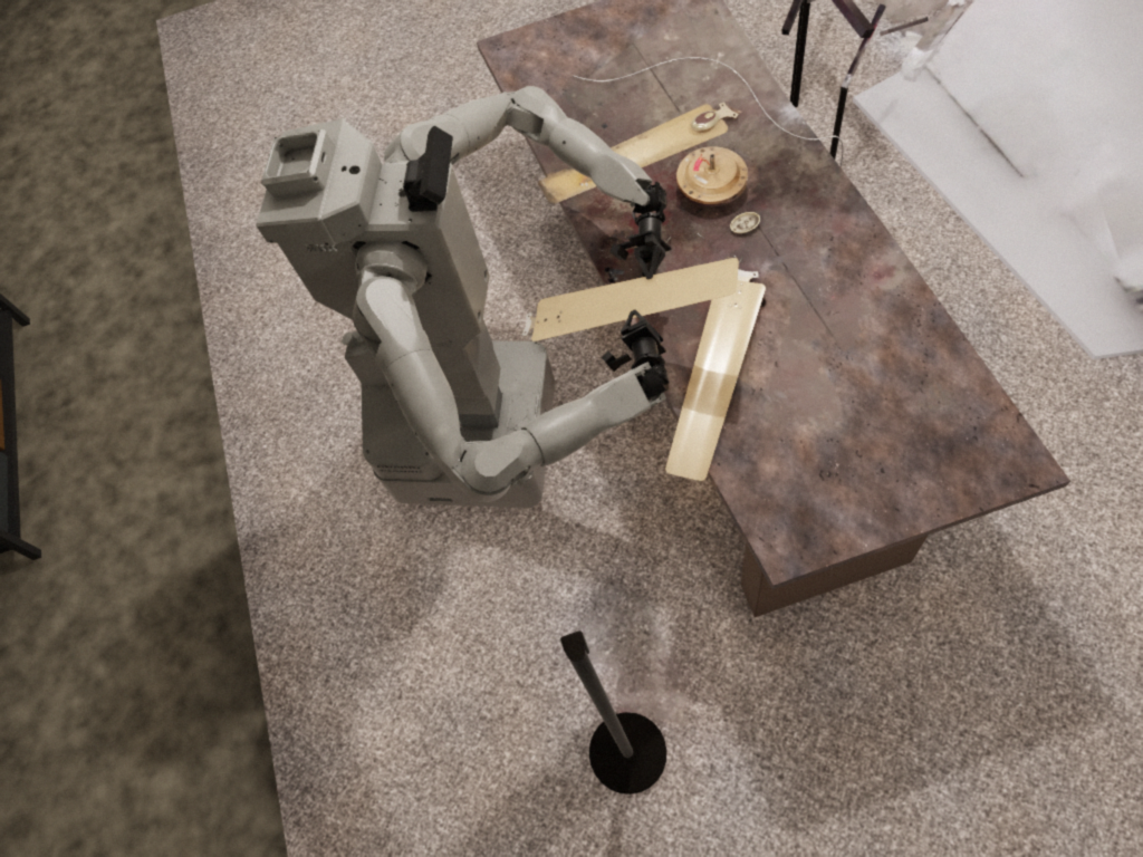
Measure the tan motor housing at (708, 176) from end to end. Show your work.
Actual span ~ 19.6 cm
Endpoints: (676, 176), (747, 176)
Span in the image = 747 - 676 = 71 px
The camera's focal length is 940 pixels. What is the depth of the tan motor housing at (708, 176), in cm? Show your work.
Distance from the camera = focal length * actual span / span in the image = 940 * 19.6 / 71 = 259.5 cm
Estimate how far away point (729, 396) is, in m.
2.363
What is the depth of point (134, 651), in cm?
299.2
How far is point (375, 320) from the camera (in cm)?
197.6
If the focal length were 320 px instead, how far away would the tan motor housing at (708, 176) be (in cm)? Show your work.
Distance from the camera = focal length * actual span / span in the image = 320 * 19.6 / 71 = 88.3 cm
